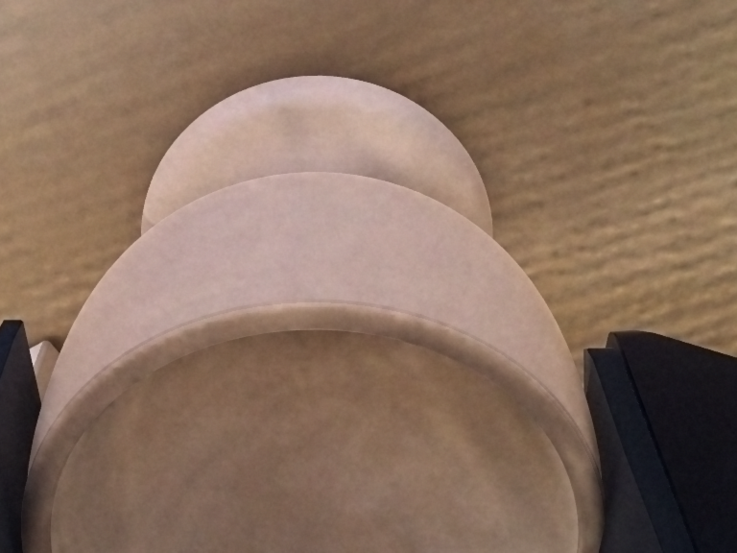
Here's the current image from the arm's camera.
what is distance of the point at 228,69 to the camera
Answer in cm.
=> about 16.1 cm
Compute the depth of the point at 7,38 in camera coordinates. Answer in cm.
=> about 15.8 cm
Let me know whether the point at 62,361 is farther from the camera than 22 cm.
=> no
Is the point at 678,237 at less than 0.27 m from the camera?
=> yes
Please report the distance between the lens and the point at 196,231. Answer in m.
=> about 0.093 m
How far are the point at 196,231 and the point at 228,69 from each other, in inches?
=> about 2.9 in
